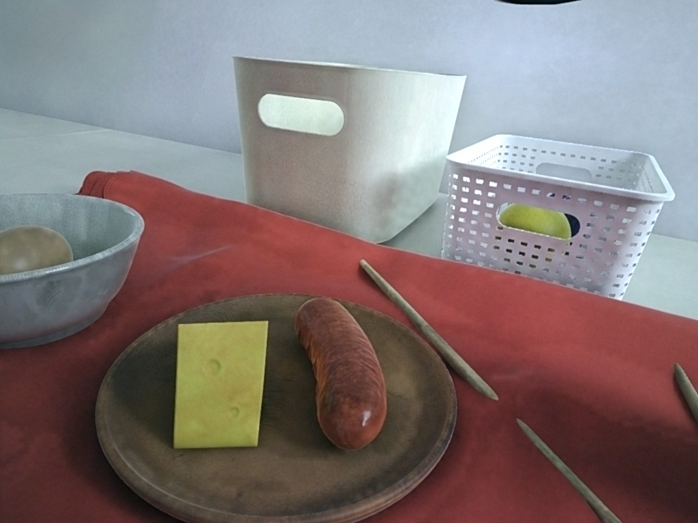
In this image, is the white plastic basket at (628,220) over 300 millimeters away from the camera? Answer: Yes.
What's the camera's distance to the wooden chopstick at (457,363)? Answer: Looks like 240 millimeters.
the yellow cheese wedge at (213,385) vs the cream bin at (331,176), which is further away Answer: The cream bin is the farther one.
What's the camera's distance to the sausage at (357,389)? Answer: 174 millimeters from the camera.
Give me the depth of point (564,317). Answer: That's 288 millimeters.
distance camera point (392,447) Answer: Estimated at 184 millimeters.
